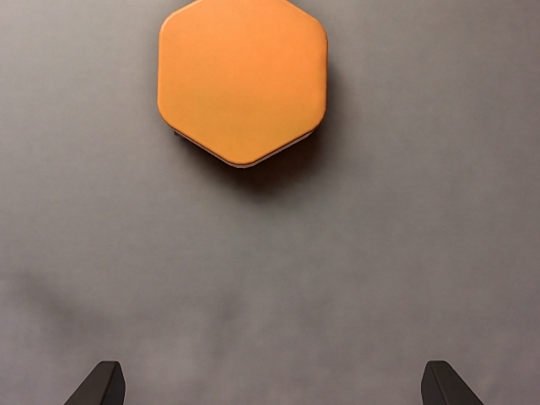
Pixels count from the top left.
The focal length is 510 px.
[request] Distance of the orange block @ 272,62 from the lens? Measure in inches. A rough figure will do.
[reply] 6 inches
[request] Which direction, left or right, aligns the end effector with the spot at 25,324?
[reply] Left
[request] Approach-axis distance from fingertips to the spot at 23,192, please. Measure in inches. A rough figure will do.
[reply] 2 inches
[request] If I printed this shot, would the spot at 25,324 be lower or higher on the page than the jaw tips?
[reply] Higher
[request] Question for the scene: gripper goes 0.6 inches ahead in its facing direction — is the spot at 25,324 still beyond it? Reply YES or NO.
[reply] YES
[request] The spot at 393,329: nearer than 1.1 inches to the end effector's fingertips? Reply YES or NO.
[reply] NO
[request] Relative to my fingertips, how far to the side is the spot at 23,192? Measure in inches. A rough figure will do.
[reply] 3 inches left
